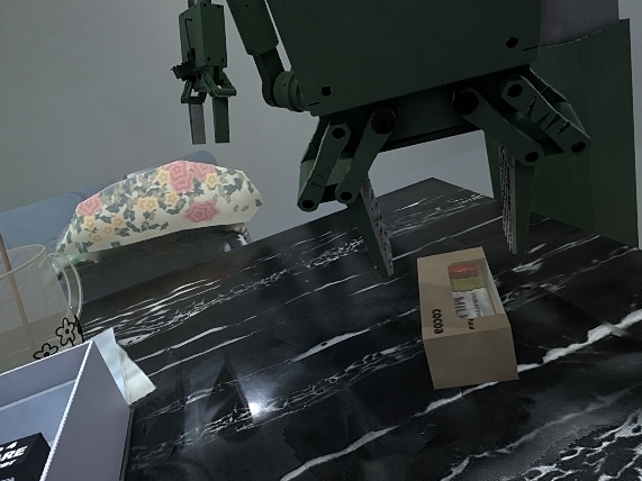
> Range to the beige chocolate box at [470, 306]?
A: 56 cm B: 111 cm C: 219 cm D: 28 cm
D: 28 cm
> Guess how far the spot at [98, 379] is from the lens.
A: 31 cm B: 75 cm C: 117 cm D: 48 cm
A: 31 cm
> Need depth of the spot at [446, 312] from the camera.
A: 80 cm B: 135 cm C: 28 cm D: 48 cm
C: 28 cm
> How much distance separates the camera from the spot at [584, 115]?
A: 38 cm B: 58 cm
B: 58 cm
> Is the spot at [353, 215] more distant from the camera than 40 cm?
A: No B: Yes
A: No
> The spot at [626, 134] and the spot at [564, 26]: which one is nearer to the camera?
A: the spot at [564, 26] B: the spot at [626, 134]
A: the spot at [564, 26]
